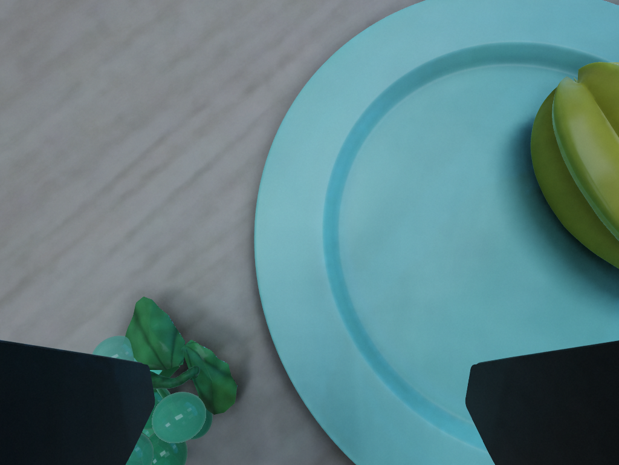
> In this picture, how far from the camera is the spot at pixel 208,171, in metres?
Around 0.195 m
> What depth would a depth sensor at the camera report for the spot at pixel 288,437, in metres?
Around 0.171 m
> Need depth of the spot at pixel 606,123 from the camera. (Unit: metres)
Around 0.147 m
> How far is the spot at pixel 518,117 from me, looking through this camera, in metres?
Around 0.191 m
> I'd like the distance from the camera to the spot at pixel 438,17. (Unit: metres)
Around 0.194 m
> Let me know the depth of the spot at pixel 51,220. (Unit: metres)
Around 0.191 m
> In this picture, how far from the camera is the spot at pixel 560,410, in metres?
Around 0.061 m
